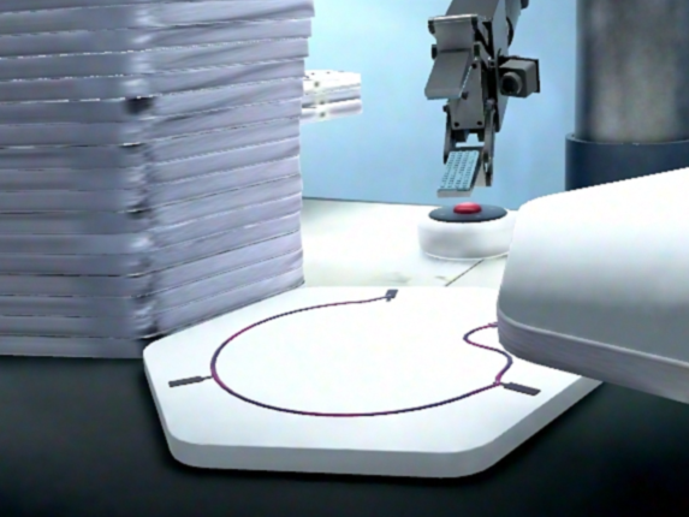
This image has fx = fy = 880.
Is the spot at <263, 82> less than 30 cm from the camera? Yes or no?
No
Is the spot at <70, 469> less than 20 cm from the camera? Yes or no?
No
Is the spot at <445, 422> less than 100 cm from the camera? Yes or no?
Yes
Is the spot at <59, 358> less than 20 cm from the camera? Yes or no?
No
